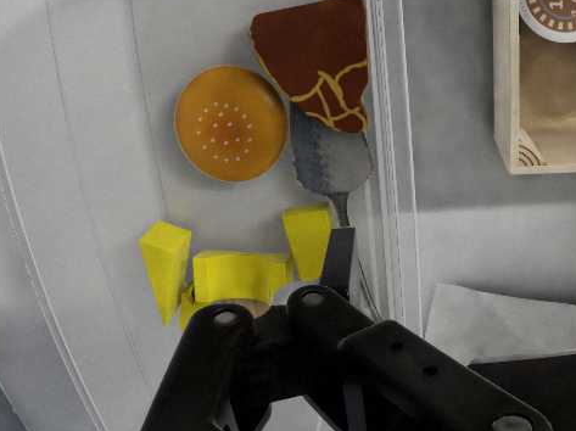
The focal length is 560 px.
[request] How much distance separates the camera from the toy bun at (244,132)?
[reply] 12.5 inches
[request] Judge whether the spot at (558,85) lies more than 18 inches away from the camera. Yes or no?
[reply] No
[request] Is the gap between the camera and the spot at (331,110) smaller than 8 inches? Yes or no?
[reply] No
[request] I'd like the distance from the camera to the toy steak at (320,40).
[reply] 11.4 inches
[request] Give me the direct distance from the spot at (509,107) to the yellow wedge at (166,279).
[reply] 9.2 inches
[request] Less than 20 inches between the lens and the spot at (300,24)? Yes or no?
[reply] Yes
